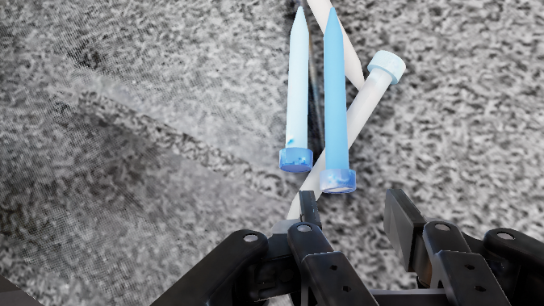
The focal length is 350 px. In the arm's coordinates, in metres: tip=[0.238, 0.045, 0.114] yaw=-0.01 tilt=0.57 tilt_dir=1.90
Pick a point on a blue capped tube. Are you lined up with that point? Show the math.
Blue capped tube: pixel (339, 151)
Spot straight below the gripper: (351, 216)
Error right in the image ≈ -0.004 m
Error up in the image ≈ 0.037 m
Image right, in the arm's axes = (cos(yaw), sin(yaw)) = (cos(-0.01), sin(-0.01)) = (1.000, -0.010)
Image up, in the arm's axes = (-sin(yaw), cos(yaw)) = (0.010, 1.000)
Move = error right · image right + error up · image up = -0.004 · (1.000, -0.010) + 0.037 · (0.010, 1.000) = (-0.004, 0.037) m
Target = tip + move = (0.238, 0.045) + (-0.004, 0.037) = (0.234, 0.082) m
Length of the move = √((-0.004)² + 0.037²) = 0.037 m
Lined up (within 0.02 m)? 0.037 ≥ 0.02, so no
